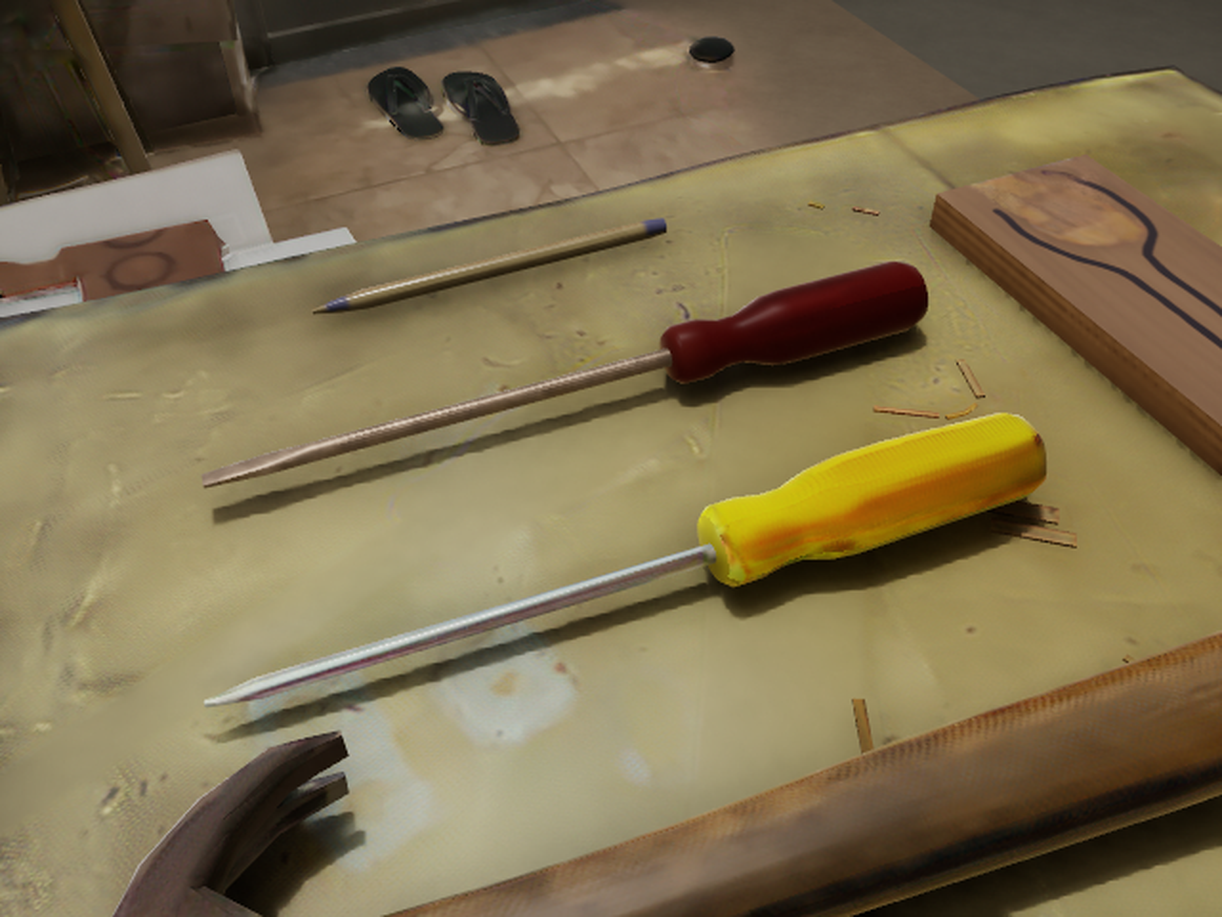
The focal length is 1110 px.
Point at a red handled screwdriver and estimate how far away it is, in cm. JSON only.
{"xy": [848, 319], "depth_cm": 37.1}
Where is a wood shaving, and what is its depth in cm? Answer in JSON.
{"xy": [997, 528], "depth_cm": 32.7}
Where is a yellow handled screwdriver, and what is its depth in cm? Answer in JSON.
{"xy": [888, 474], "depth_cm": 30.5}
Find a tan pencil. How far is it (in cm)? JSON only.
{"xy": [617, 239], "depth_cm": 42.6}
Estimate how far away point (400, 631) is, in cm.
30.3
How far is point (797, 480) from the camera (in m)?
0.310
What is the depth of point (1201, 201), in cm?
44.8
